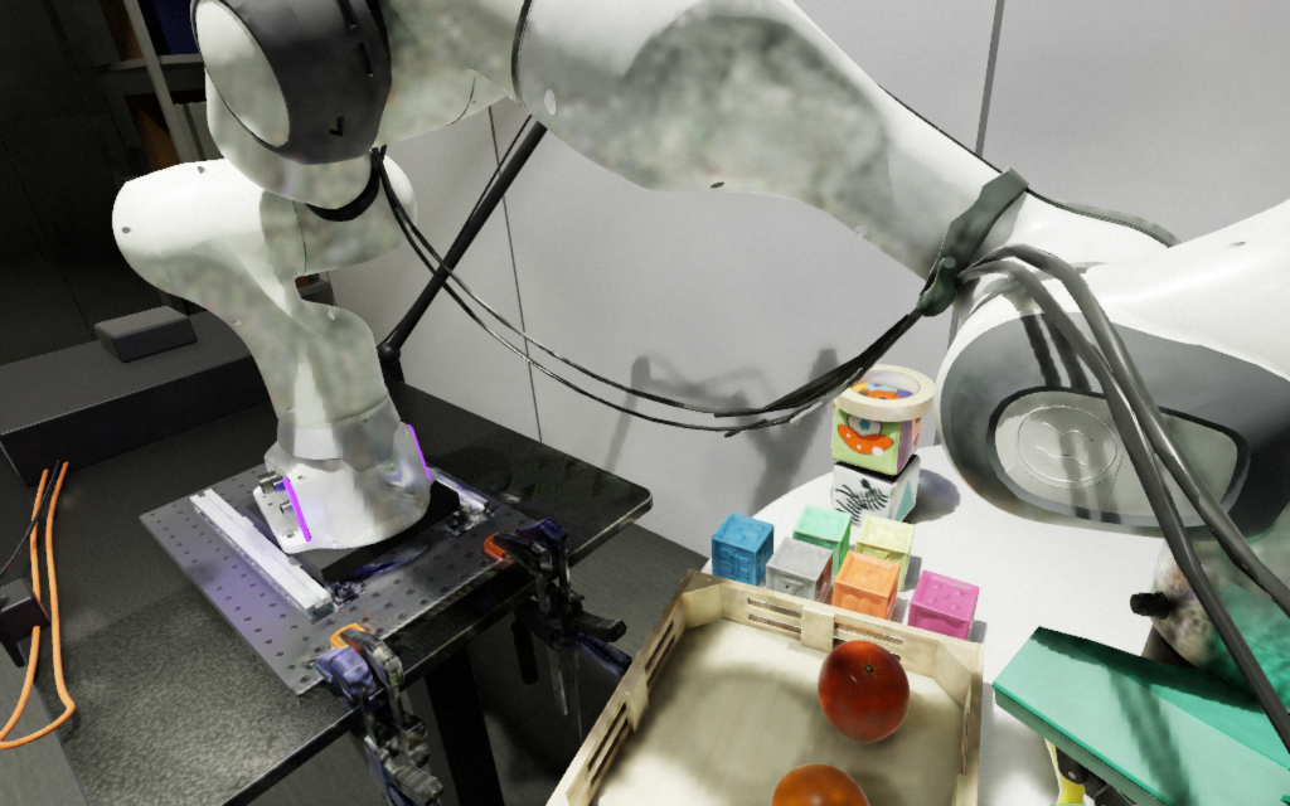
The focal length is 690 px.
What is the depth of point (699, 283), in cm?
155.8
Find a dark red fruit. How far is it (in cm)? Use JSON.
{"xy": [863, 699], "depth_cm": 54.4}
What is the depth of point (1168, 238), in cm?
31.7
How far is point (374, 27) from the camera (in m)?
0.313
